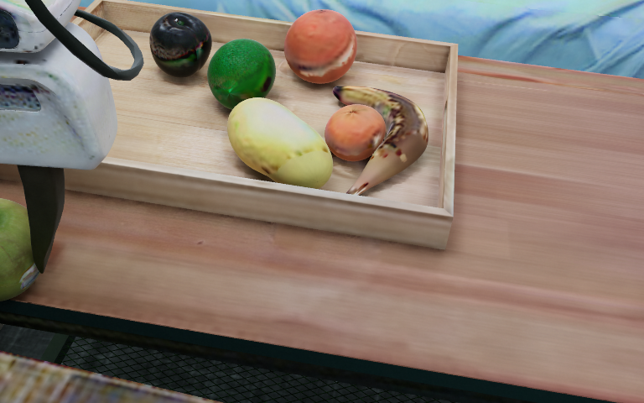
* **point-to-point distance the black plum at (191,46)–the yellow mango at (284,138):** 0.192 metres.
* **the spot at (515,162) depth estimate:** 0.622 metres.
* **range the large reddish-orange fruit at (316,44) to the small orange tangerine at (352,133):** 0.129 metres.
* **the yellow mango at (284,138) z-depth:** 0.533 metres.
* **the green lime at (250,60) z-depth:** 0.613 metres.
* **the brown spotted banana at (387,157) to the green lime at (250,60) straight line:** 0.160 metres.
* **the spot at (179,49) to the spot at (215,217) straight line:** 0.209 metres.
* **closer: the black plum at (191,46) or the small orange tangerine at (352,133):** The small orange tangerine.
